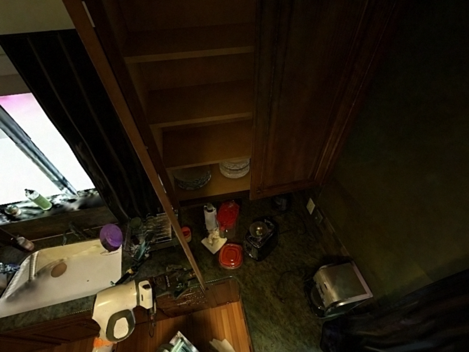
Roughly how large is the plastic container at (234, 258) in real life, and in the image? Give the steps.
True size ≈ 15.8 cm
Opposite edges: (230, 267), (231, 243)
Size in pixels = √((231 − 230)² + (267 − 243)²) = 24 px
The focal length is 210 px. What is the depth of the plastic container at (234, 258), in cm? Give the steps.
Depth = focal length × true size ÷ size in pixels = 210 × 15.8 ÷ 24 = 138.2 cm
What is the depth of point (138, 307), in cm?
153.6
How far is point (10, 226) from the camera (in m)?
1.507
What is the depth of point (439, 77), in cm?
63.2
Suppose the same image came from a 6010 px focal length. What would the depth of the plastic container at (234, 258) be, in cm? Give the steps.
Depth = focal length × true size ÷ size in pixels = 6010 × 15.8 ÷ 24 = 3956.6 cm
